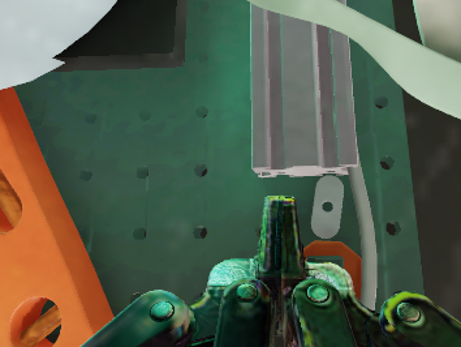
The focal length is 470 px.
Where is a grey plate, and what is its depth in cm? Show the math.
Pixel: (323, 227)
Edges: (323, 238), (331, 175)
Apparent size = √((331 − 323)² + (238 − 175)²) = 64 px
True size ≈ 2.5 cm
Distance = focal length × true size ÷ apparent size = 470 × 2.5 ÷ 64 = 18.4 cm
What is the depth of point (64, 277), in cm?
17.4
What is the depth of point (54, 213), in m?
0.188
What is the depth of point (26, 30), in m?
0.167
